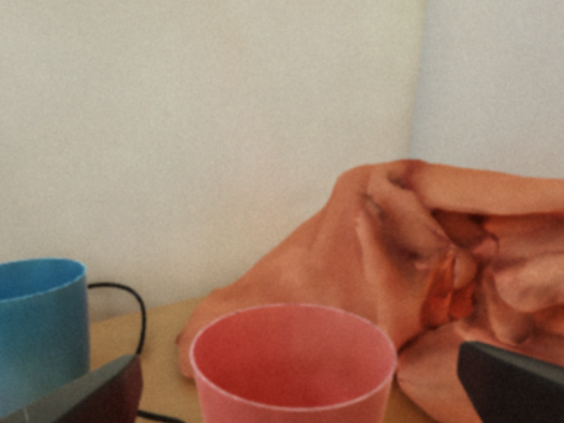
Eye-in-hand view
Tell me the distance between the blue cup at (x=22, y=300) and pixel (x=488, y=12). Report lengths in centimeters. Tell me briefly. Just about 54.5 cm.
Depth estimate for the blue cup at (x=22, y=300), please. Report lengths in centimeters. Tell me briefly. Estimated at 18.7 cm.
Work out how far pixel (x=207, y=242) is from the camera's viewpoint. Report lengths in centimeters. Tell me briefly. Close to 42.9 cm.
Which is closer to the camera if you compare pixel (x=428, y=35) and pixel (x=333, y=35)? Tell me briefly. Closer: pixel (x=333, y=35)
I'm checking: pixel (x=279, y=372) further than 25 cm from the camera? no
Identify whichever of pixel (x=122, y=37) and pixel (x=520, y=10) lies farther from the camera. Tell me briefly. That would be pixel (x=520, y=10).
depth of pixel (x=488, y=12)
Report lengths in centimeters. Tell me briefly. Close to 51.5 cm.
